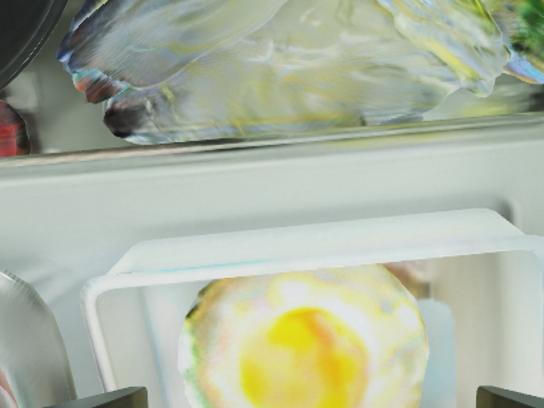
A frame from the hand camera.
What is the depth separation between the spot at (43, 319) and the spot at (414, 225), the farther of the two? By about 3.0 cm.
closest to cam between the spot at (343, 17) and the spot at (37, 394)? Going with the spot at (37, 394).
does the spot at (133, 17) exceed 40 cm in distance from the camera No
